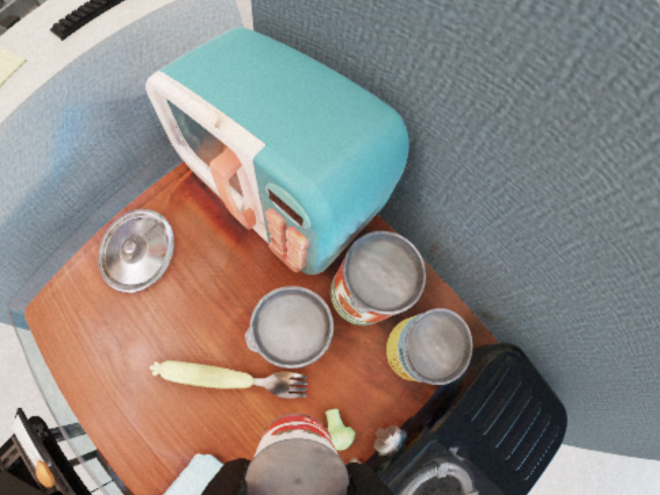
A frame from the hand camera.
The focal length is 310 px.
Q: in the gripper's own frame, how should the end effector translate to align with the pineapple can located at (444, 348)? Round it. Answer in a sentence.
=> Depth aside, aligning with the pineapple can located at (444, 348) needs a move of 13 centimetres right and 4 centimetres up.
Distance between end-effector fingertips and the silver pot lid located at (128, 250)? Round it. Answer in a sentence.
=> The distance from the fingertips to the silver pot lid located at (128, 250) is 28 centimetres.
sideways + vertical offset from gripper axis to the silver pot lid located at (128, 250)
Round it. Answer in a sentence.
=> It's 18 centimetres left and 13 centimetres up in the gripper's frame.
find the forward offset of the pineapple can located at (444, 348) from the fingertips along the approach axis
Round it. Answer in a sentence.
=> To be level with the pineapple can located at (444, 348), the gripper must still advance 11 centimetres.
